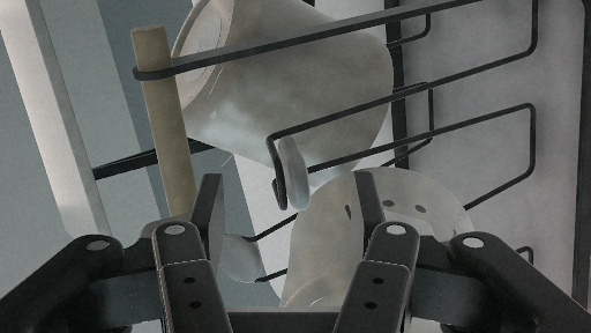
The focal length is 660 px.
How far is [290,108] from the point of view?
1.023ft

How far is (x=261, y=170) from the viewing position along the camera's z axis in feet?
2.15

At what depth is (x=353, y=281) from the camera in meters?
0.14

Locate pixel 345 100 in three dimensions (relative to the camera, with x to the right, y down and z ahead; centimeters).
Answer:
(2.5, -3.3, 32.3)

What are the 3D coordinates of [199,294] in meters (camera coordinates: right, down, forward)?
(-0.020, 0.026, 0.134)

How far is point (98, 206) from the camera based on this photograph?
1548mm

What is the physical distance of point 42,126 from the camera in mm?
1880

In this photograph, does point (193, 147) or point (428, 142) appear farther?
point (193, 147)

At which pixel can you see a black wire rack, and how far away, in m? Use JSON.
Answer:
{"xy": [297, 180], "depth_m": 0.226}

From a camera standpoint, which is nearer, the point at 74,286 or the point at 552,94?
the point at 74,286

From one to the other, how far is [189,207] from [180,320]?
14.5 cm

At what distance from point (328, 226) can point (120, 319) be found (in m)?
0.13

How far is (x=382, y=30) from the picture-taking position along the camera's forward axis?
0.42 m

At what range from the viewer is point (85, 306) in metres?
0.16

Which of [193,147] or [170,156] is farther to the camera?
[193,147]

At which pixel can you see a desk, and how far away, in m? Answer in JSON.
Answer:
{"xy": [67, 191], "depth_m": 1.819}

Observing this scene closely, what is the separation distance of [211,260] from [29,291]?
0.05 meters

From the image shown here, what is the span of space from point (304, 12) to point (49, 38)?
1.31m

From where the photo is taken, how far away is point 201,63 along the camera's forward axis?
25.4cm
